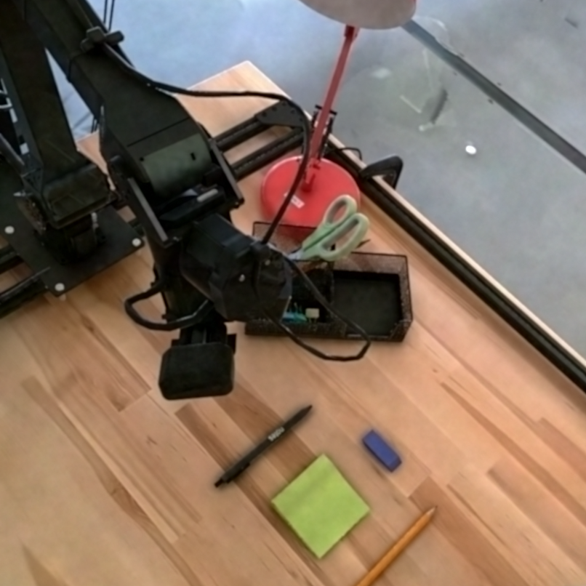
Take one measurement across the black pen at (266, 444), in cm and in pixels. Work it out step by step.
True size ≈ 14.1 cm
Endpoints: (215, 487), (312, 406)
Apparent size = √((312 - 215)² + (487 - 406)²) = 126 px
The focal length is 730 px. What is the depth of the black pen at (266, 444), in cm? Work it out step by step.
Distance from the camera = focal length · true size / apparent size = 730 · 14.1 / 126 = 81.7 cm
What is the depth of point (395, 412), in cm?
87.7
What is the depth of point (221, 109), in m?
1.097
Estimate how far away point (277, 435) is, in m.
0.821
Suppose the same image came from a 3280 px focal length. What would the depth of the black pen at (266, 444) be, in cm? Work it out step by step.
Distance from the camera = focal length · true size / apparent size = 3280 · 14.1 / 126 = 367.0 cm
